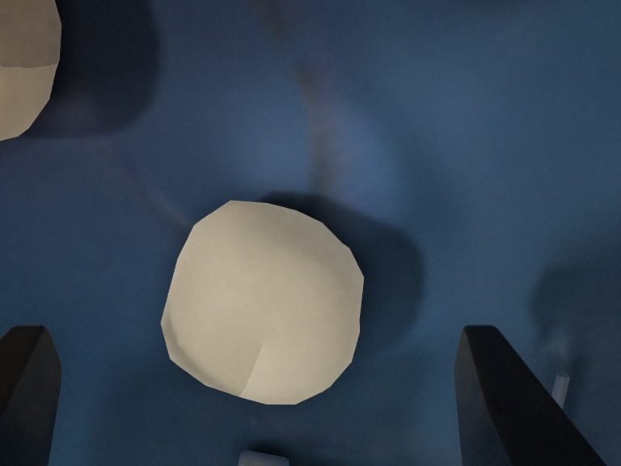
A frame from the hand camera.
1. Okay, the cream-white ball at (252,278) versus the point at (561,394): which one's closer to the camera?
Pretty sure it's the cream-white ball at (252,278).
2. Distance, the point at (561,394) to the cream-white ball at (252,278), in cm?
About 6.5 cm, straight-line.
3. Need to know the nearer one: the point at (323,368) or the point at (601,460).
The point at (601,460) is closer to the camera.
